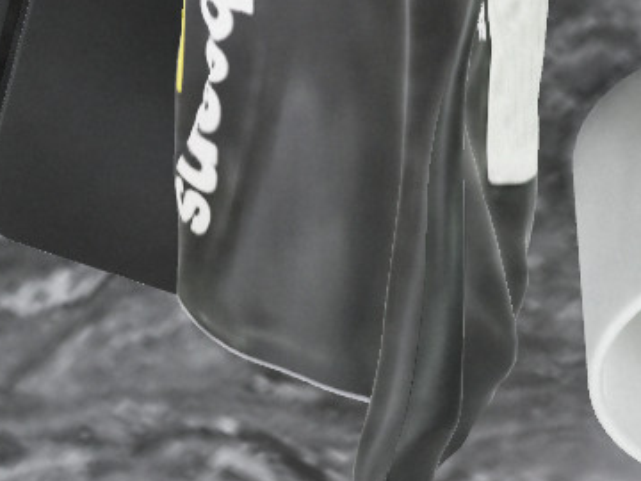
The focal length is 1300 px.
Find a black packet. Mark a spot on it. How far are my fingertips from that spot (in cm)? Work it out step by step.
Where the fingertips would meet: pixel (383, 298), depth ≈ 13.6 cm
Black packet: pixel (396, 289), depth ≈ 15.7 cm
Forward = object depth − fingertip depth = 15.7 − 13.6 = 2.1 cm
Right of the fingertips ≈ 0.1 cm
Down from the fingertips ≈ 0.2 cm
Total distance = √(forward² + right² + down²) = √(2.1² + 0.1² + 0.2²) = 2.1 cm
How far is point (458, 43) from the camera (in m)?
0.149
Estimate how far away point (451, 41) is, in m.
0.150
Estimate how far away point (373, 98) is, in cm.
19.5
